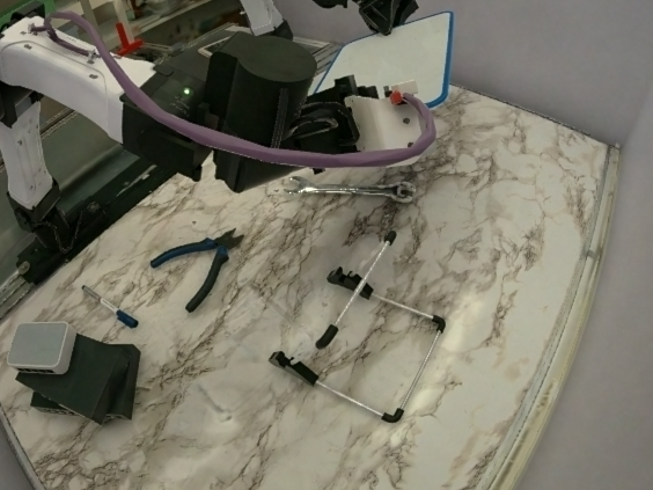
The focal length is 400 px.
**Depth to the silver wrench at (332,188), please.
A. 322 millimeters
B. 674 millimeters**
B

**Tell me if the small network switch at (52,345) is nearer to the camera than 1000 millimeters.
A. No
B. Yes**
B

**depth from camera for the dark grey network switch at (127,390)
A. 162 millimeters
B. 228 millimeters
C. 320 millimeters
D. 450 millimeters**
D

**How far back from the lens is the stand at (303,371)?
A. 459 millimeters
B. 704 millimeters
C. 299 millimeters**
A

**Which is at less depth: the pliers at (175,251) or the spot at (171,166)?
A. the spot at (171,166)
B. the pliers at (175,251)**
A

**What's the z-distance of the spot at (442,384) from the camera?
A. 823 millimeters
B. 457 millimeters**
B

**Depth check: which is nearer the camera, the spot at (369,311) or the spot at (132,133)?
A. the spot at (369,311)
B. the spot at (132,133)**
B

